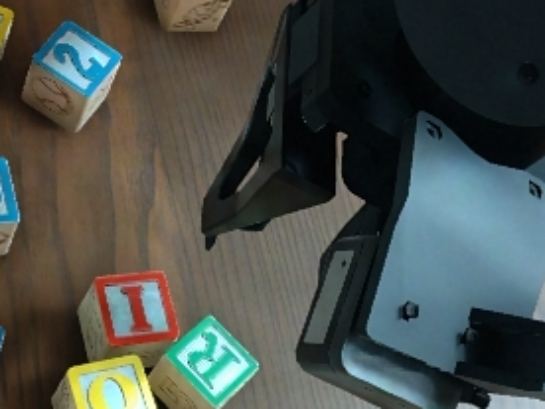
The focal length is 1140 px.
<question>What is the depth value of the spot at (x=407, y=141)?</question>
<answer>Approximately 0.313 m</answer>
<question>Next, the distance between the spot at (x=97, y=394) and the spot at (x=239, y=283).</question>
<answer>Approximately 0.104 m</answer>
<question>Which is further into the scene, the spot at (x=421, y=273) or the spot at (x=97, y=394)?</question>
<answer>The spot at (x=97, y=394)</answer>
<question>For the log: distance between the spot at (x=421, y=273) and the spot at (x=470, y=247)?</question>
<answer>Approximately 0.018 m</answer>
